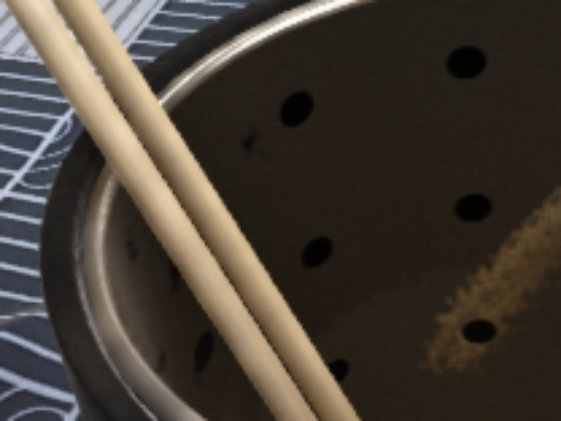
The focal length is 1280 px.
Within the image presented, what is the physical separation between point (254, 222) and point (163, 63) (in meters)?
0.034

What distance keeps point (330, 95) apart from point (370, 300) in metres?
0.044

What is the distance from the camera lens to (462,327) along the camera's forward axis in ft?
0.767

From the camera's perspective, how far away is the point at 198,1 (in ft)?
1.702

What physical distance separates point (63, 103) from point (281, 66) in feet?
0.973

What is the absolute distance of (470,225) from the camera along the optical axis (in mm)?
219

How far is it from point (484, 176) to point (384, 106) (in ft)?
0.075

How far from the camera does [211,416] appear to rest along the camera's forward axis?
0.205 m

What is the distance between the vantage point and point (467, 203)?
8.49 inches

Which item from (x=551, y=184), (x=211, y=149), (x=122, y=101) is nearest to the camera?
(x=122, y=101)

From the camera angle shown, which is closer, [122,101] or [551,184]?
[122,101]

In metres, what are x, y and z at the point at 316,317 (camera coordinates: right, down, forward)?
(0.006, 0.018, 0.220)

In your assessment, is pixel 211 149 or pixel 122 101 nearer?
pixel 122 101

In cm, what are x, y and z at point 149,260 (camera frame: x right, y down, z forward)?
(-1.8, 0.7, 17.6)

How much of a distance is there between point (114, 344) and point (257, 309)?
42 millimetres

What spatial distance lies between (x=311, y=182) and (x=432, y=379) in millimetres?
57

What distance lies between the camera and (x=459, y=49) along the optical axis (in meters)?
0.197

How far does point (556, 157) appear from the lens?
207 mm

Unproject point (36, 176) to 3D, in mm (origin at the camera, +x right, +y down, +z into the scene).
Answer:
(-84, -12, 440)

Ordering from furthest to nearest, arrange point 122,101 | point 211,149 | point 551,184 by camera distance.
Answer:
point 551,184
point 211,149
point 122,101

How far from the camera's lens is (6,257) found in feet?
1.337

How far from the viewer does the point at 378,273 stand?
0.222m
